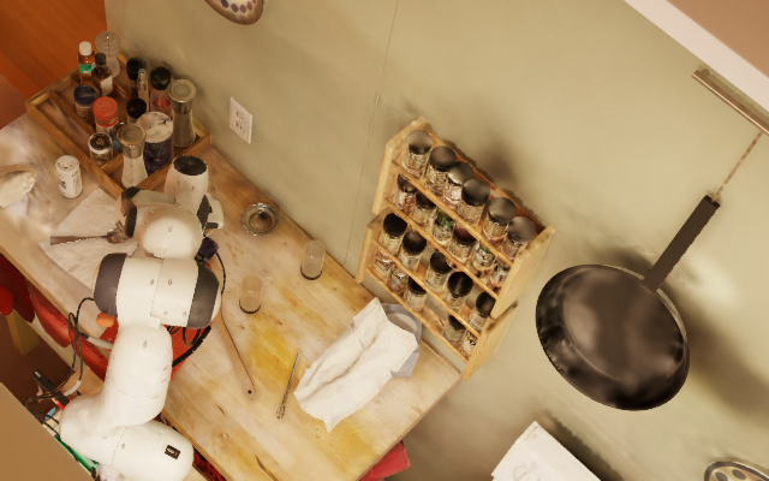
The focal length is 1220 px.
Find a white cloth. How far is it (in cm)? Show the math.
Location: (337, 390)
Edges: (310, 414), (394, 324)
Span in the image = sqrt((394 - 310)^2 + (414 - 324)^2) = 123 px
Physical span: about 26.5 cm
Depth = focal length * physical span / span in the image = 1220 * 26.5 / 123 = 262.8 cm
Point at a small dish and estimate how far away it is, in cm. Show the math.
Location: (261, 220)
Edges: (240, 218), (279, 218)
Span in the image = 279 - 240 = 39 px
Physical span: about 9.3 cm
Depth = focal length * physical span / span in the image = 1220 * 9.3 / 39 = 290.9 cm
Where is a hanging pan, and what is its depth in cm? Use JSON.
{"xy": [615, 348], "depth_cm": 205.7}
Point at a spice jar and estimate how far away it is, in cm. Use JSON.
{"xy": [474, 195], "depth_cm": 213.8}
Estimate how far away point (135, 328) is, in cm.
205.3
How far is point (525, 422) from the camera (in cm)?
270.0
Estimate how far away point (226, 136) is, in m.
2.90
